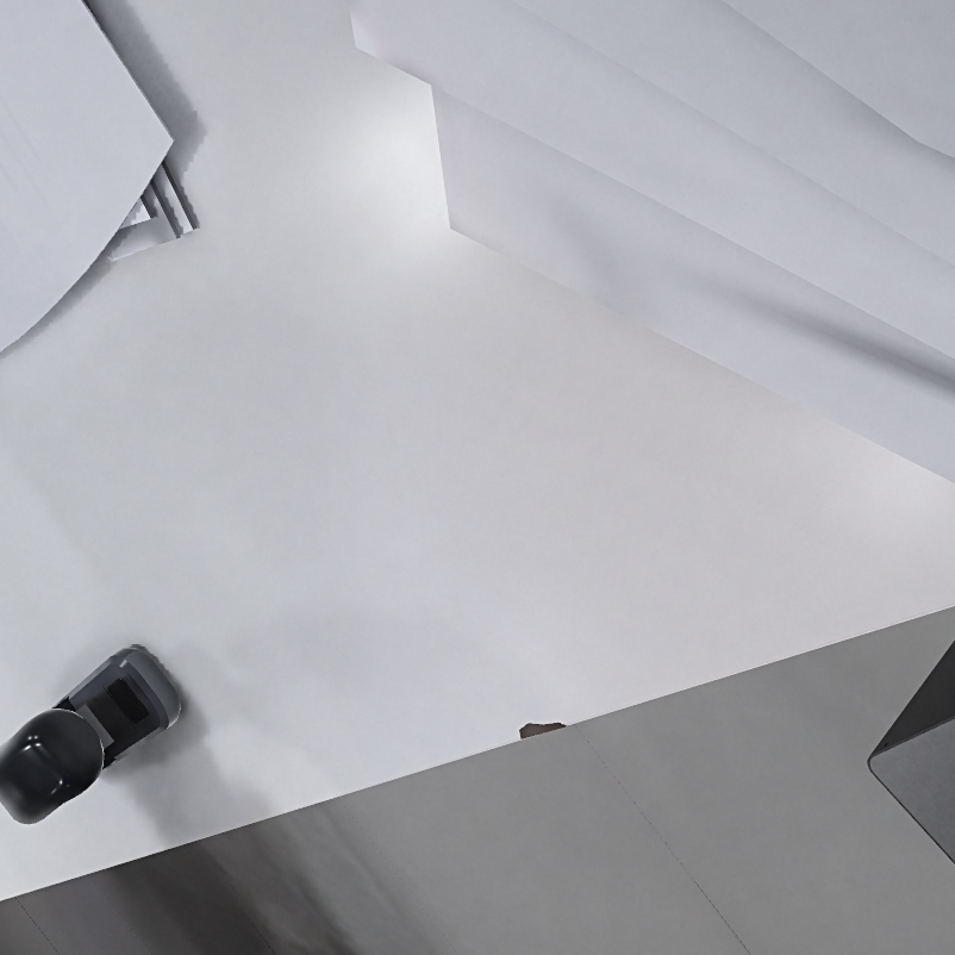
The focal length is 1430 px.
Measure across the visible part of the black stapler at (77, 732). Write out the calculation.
Actual size ~ 2.9 cm
Endpoints: (56, 704), (105, 769)
Size in the image = sqrt((105 - 56)**2 + (769 - 704)**2) = 81 px
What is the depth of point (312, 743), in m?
0.432
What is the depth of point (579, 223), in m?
0.204
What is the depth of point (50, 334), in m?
0.409
